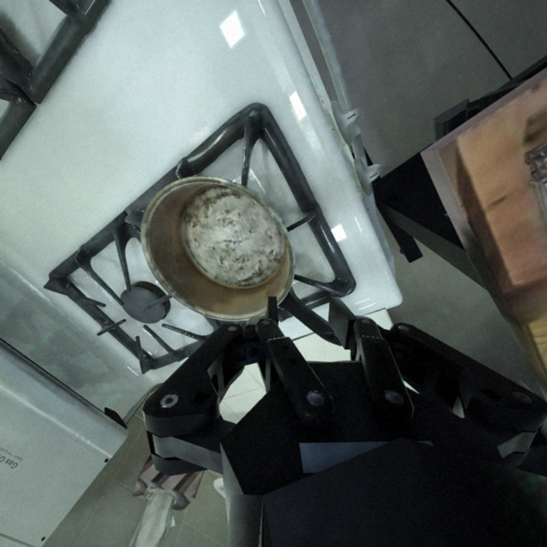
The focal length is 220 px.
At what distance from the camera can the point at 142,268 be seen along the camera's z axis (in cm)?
38.1

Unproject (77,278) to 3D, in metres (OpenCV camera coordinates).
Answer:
(-0.358, 0.010, 0.398)

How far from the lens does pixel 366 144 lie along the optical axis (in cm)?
99.4

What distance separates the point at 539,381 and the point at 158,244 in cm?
70.2

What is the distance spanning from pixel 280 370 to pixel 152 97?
0.310m

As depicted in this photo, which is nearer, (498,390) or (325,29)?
(498,390)

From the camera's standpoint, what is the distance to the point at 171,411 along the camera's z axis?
0.226 feet

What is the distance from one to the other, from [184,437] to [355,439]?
0.173 ft

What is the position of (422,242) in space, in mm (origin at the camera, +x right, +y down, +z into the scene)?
(510, -106, 746)

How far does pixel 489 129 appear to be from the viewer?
245 mm

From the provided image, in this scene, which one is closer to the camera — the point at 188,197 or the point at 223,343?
the point at 223,343

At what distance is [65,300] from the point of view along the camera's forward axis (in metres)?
0.414

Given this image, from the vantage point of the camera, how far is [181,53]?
0.218m

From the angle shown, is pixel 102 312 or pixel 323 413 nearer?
pixel 323 413

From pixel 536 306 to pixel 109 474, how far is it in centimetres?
83.9

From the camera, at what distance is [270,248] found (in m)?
0.272

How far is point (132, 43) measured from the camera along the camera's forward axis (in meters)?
0.220

